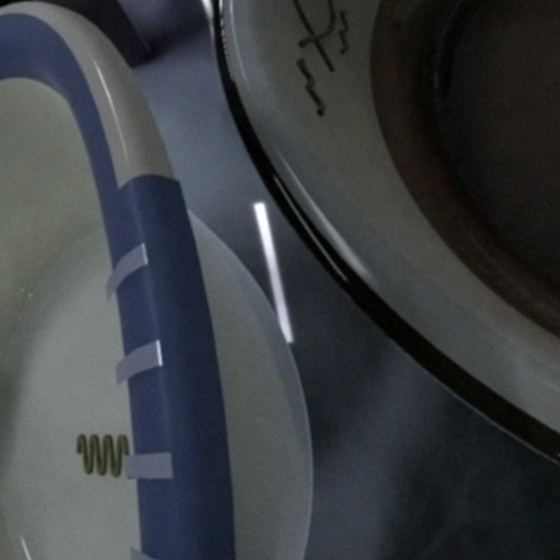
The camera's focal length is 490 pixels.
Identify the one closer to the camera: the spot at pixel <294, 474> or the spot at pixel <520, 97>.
The spot at pixel <294, 474>

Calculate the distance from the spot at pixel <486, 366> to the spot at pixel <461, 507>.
135 millimetres

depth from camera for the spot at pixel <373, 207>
141 millimetres

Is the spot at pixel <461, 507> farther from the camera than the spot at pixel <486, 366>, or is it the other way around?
The spot at pixel <461, 507>

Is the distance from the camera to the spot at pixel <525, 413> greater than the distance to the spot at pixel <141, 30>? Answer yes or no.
No

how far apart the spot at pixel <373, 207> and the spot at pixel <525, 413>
71 millimetres

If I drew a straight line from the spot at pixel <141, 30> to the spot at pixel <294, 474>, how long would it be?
385 millimetres

